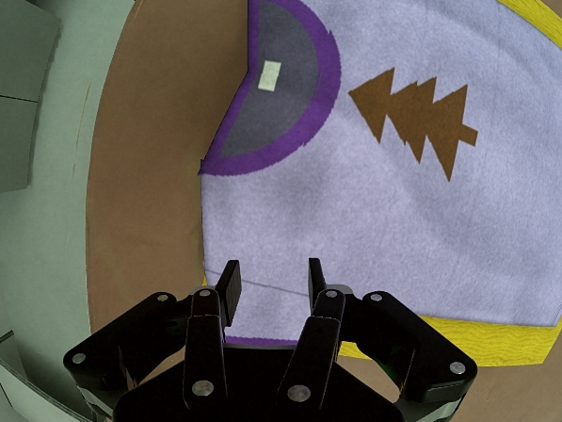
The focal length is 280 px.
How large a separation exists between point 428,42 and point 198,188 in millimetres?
253

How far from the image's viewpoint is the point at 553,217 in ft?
0.611

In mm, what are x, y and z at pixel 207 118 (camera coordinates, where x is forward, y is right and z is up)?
(266, -74, 94)

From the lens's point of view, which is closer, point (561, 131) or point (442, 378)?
point (442, 378)

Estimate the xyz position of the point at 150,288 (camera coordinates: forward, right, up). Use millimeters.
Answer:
(302, -157, -93)

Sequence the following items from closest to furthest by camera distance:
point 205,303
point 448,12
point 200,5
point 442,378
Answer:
1. point 442,378
2. point 205,303
3. point 448,12
4. point 200,5

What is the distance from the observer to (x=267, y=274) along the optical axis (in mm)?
207

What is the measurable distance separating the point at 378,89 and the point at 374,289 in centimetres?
15.2

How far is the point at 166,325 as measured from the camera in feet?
0.354

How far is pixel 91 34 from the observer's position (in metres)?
0.928

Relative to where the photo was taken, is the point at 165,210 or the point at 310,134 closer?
the point at 310,134

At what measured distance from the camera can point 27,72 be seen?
811mm

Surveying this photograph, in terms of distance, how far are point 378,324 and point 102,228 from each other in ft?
1.052

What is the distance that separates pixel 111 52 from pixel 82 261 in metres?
0.989

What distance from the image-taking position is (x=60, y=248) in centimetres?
111.3

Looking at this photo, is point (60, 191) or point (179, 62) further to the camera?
point (60, 191)

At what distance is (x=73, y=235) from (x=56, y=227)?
14.0 centimetres

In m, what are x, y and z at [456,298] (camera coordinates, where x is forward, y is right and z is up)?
(0.204, 0.153, -0.077)

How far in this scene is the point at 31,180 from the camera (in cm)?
106.3

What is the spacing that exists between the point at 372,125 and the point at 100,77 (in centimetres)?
128.2

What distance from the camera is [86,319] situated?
46.29 inches

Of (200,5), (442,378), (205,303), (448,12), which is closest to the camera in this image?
(442,378)

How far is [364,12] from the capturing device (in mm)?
170
